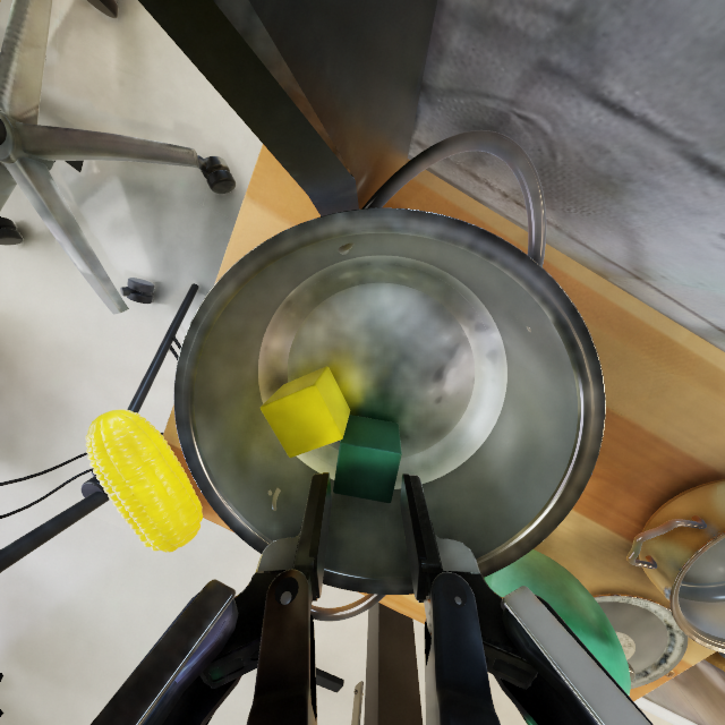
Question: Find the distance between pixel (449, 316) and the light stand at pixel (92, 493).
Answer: 22.7 inches

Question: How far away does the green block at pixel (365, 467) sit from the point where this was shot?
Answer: 4.9 inches

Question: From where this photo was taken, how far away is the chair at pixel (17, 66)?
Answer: 19.0 inches

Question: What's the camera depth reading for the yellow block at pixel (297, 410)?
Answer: 4.7 inches

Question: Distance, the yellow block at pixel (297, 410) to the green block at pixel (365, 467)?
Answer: 1.6 inches

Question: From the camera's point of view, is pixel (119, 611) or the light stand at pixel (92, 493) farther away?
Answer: pixel (119, 611)

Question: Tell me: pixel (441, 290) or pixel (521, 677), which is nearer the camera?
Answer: pixel (521, 677)

